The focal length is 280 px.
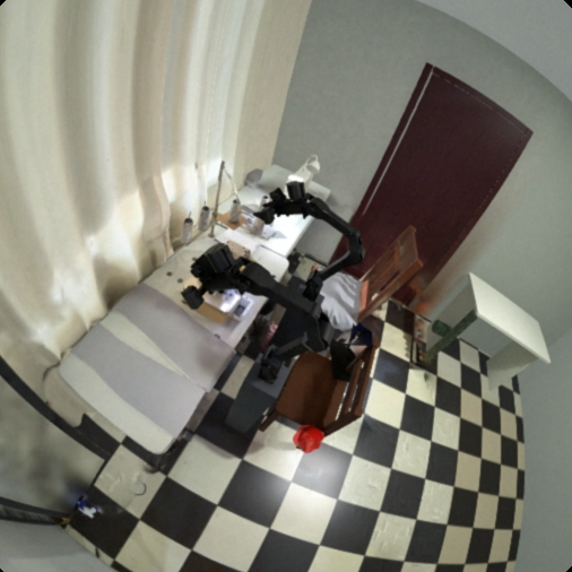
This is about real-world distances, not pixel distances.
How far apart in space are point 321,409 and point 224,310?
2.310ft

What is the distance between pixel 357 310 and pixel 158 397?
123.3cm

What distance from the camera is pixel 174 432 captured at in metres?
0.756

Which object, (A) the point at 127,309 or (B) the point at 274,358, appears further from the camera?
(A) the point at 127,309

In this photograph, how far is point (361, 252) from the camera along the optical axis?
104.1 centimetres

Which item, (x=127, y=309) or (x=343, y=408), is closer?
(x=127, y=309)

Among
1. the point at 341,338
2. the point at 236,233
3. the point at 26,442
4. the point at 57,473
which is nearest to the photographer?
the point at 26,442

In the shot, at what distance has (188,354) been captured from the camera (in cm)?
96.4

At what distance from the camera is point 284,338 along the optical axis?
1.495 m

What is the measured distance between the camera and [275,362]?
88.3cm

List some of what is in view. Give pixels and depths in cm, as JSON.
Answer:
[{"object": "metal thread stand", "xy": [197, 231], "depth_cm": 123.3}, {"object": "wooden chair", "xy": [406, 247], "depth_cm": 145.0}]

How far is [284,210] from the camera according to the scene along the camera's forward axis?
1051mm

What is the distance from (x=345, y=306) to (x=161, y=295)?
106.0cm

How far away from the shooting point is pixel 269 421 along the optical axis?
134.3 centimetres

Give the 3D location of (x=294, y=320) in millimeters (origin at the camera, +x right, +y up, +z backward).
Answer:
(42, -172, -1366)

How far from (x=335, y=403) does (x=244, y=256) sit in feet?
2.808

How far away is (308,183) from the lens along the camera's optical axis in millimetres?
1965

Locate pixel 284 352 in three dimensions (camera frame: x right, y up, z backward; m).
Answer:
(-0.005, -0.205, -0.839)
